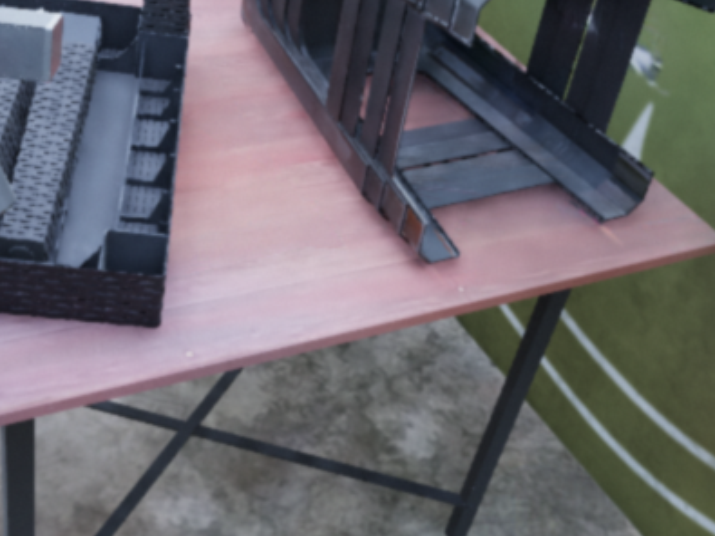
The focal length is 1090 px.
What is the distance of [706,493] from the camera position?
188.5 centimetres

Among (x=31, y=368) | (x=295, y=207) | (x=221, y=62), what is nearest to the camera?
(x=31, y=368)

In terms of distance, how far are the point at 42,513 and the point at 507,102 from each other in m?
1.017

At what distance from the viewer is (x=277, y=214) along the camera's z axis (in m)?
1.348

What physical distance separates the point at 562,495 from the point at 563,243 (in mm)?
820

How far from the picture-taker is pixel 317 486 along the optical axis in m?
1.982

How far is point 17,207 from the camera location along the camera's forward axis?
1.177m

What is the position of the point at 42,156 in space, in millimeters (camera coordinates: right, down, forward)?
(-364, -129, 1241)

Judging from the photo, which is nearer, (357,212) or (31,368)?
(31,368)

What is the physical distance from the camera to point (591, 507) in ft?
6.823

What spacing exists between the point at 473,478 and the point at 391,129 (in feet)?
2.492

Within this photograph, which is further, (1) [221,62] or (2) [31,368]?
(1) [221,62]

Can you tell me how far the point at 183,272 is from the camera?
4.058ft

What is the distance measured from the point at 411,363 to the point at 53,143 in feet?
3.820

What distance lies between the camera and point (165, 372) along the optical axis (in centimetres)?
112.0

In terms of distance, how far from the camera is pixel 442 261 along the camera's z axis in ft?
4.406

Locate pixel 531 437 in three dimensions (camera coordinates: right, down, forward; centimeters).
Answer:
(34.0, 33.3, 218.3)

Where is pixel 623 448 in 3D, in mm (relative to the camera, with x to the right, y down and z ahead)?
(483, 328, 2036)

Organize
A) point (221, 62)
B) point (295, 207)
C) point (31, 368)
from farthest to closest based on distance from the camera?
point (221, 62) > point (295, 207) > point (31, 368)

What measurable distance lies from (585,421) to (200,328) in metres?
1.132

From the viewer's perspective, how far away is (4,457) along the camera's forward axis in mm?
1244

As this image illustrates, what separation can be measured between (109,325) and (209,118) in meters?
0.420
